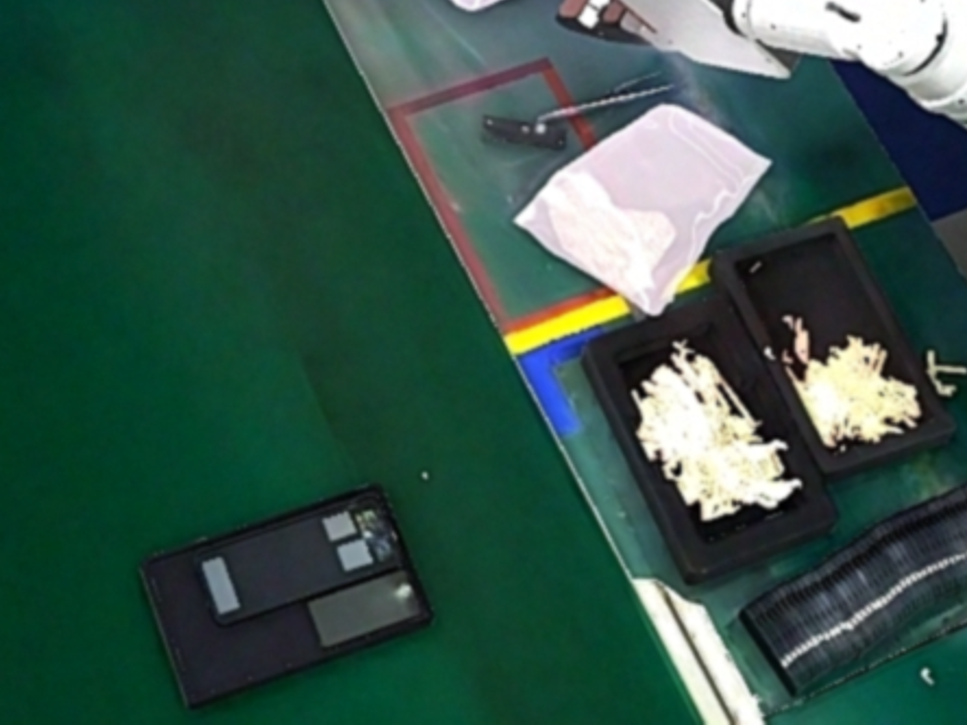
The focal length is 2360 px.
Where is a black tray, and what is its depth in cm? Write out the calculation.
Location: (735, 549)
Edge pixels: (651, 316), (766, 558)
Size in the image = sqrt((766 - 651)^2 + (558 - 316)^2) = 268 px
Actual size: about 21.8 cm
Distance = focal length * actual size / size in the image = 2360 * 21.8 / 268 = 192.0 cm
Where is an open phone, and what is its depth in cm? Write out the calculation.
Location: (275, 567)
Edge pixels: (202, 592), (391, 529)
Size in the image = sqrt((391 - 202)^2 + (592 - 529)^2) = 199 px
Actual size: about 14.9 cm
Distance = focal length * actual size / size in the image = 2360 * 14.9 / 199 = 176.7 cm
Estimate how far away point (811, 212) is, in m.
2.020
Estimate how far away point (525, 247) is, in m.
1.959
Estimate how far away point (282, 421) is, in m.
1.845
